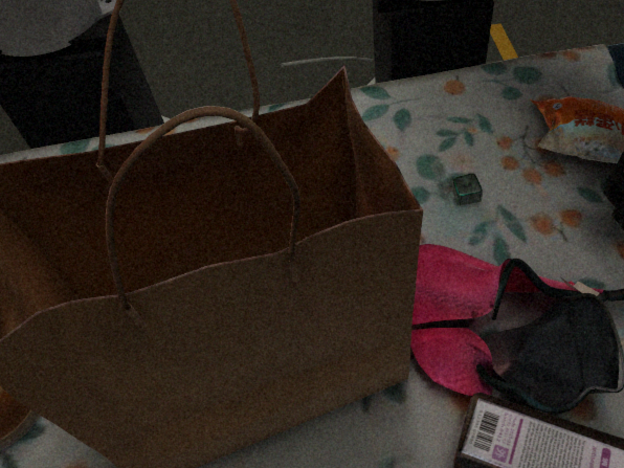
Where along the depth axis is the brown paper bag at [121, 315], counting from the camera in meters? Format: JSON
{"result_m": 0.314}

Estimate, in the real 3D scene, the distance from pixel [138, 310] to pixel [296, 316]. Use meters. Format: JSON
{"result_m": 0.093}

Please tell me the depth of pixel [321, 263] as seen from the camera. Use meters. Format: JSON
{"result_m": 0.331}

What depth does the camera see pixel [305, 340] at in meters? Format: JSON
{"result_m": 0.406}

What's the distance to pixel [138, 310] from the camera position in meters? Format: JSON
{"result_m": 0.313}

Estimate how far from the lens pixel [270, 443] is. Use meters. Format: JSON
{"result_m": 0.510}

